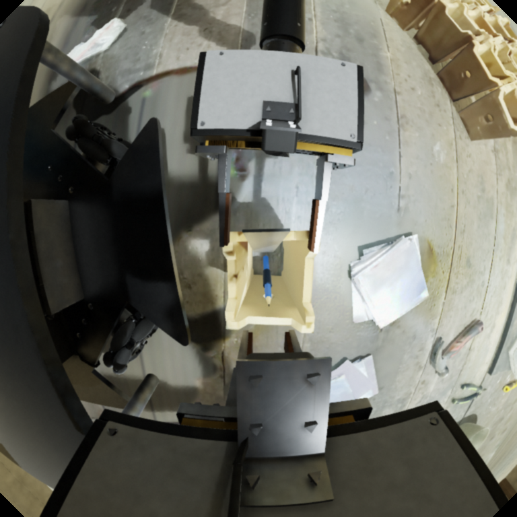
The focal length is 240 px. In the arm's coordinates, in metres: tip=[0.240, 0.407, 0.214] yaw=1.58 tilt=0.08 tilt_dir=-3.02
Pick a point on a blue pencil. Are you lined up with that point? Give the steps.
Blue pencil: at (266, 279)
Where the gripper would land: (265, 283)
Gap right in the image ≈ 0.003 m
Gap up in the image ≈ 0.004 m
Image right, in the arm's axes = (cos(yaw), sin(yaw)) = (cos(1.58), sin(1.58)) = (-0.009, 1.000)
Image up, in the arm's axes = (-sin(yaw), cos(yaw)) = (-1.000, -0.009)
Move = gap right × image right + gap up × image up = 0.003 × (-0.009, 1.000) + 0.004 × (-1.000, -0.009) = (-0.004, 0.003) m
Target = tip + move = (0.240, 0.407) + (-0.004, 0.003) = (0.236, 0.410) m
Distance to move = √((-0.004)² + 0.003²) = 0.005 m
Lined up (within 0.02 m)? 0.005 < 0.02, so yes
